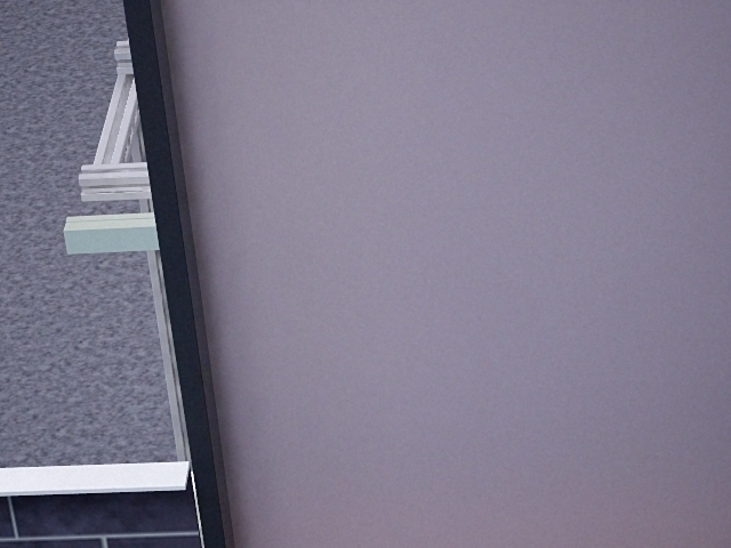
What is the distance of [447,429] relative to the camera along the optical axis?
146.0 centimetres

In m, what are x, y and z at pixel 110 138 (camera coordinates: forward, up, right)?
(2.002, 0.103, -0.194)

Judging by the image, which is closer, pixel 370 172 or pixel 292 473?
pixel 370 172

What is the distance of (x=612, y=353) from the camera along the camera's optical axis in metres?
1.427

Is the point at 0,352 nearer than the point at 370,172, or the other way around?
the point at 370,172

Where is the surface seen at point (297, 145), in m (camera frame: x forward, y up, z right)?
(1.367, 0.067, -0.035)

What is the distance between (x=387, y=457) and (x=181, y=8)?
296 millimetres

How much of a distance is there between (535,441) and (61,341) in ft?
4.709

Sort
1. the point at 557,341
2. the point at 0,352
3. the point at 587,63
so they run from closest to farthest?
the point at 587,63 → the point at 557,341 → the point at 0,352

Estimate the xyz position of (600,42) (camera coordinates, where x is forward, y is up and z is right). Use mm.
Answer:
(1325, 116, 118)

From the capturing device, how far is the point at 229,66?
134.4 centimetres

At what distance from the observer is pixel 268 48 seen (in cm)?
133.7

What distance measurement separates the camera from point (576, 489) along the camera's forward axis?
4.848 feet

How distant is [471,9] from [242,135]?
5.48 inches

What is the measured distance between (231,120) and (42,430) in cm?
138.1

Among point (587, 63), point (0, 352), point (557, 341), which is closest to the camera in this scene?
point (587, 63)

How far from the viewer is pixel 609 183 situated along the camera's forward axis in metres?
1.369

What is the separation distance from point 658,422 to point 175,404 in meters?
0.873

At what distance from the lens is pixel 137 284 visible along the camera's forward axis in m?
2.918

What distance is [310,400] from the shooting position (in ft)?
4.771

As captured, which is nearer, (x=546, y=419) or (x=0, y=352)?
(x=546, y=419)

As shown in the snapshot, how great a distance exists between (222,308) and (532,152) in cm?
19.4

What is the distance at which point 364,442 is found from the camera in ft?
4.816
